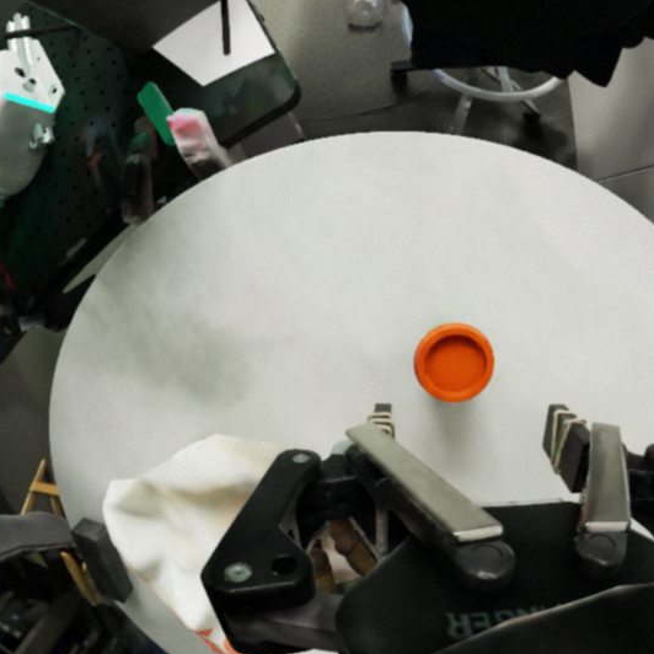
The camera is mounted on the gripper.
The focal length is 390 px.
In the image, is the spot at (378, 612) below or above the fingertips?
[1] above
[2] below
2
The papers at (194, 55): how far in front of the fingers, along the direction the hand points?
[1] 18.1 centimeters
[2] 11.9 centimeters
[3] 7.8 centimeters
1
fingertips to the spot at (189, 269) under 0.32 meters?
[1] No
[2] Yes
2
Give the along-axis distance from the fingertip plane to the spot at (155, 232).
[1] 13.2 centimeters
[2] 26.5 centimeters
1
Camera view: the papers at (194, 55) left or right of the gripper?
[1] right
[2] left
2
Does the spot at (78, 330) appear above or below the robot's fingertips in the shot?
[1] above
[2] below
1
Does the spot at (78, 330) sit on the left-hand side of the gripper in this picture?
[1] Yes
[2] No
1
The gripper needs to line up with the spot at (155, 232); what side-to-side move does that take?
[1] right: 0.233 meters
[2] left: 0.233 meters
2
